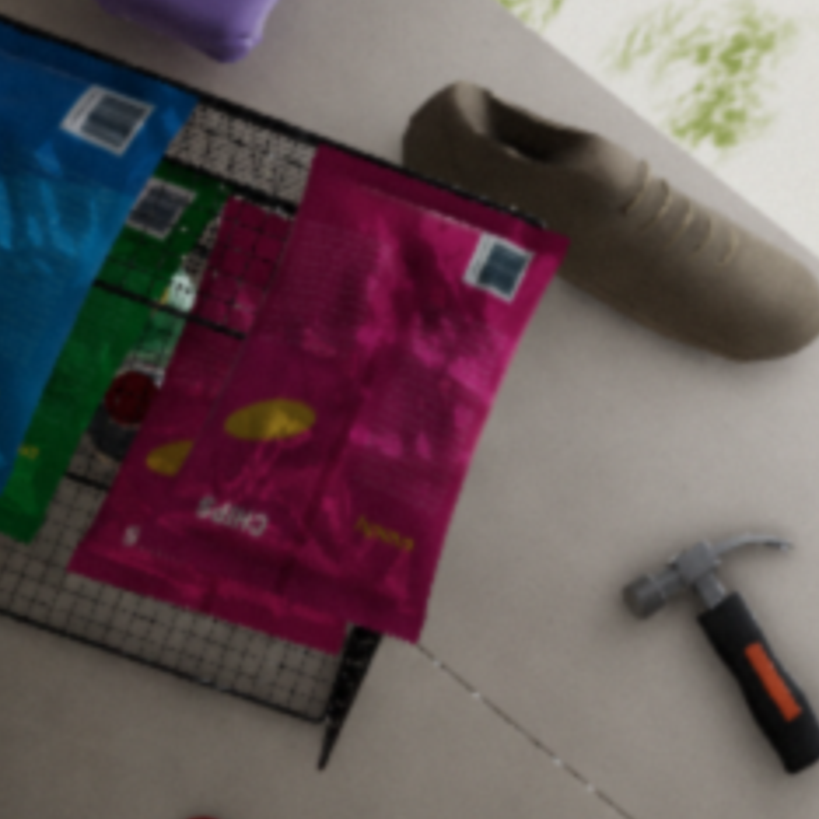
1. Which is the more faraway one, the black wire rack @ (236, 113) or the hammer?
hammer
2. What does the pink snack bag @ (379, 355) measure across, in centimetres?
11.8
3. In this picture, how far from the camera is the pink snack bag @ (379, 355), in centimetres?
74.5
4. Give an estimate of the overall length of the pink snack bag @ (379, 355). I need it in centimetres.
20.7
